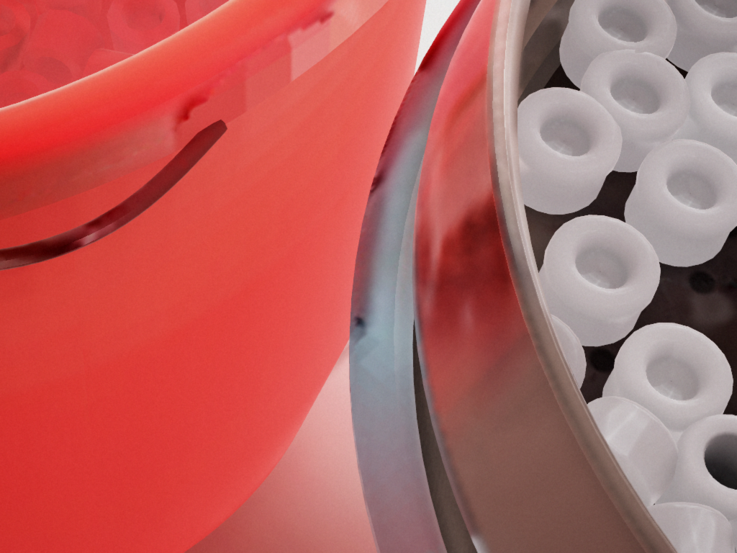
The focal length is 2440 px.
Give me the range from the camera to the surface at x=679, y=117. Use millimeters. 524
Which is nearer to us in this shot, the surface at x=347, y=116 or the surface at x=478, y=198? surface at x=478, y=198
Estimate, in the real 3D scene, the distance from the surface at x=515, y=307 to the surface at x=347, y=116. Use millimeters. 232
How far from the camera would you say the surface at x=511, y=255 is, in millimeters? 421
